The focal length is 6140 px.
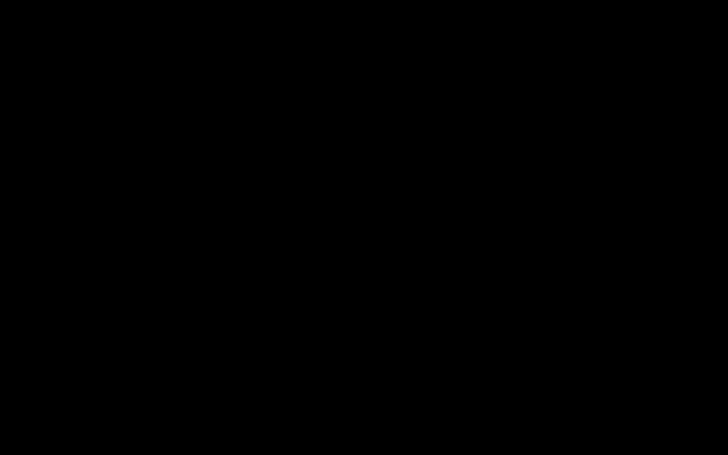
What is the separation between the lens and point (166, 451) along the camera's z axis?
401.1 centimetres

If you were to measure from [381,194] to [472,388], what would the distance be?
0.141 metres

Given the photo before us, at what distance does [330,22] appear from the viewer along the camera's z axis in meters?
3.819

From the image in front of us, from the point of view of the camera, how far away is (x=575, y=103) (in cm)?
377.8

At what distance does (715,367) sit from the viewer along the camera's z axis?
12.541ft

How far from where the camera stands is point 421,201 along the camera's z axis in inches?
151.63

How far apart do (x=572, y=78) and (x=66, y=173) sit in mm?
368

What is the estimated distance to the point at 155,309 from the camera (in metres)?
3.964

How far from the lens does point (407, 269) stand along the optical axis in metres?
3.878

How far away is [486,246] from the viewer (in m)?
3.847

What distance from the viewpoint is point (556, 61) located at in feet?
12.367

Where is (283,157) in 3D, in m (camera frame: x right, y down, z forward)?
(-0.051, -0.044, 3.876)

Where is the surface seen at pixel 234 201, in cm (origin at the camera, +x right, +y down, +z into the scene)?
(-8.2, -1.6, 390.5)

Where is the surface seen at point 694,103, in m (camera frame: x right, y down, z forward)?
(0.201, -0.075, 3.746)
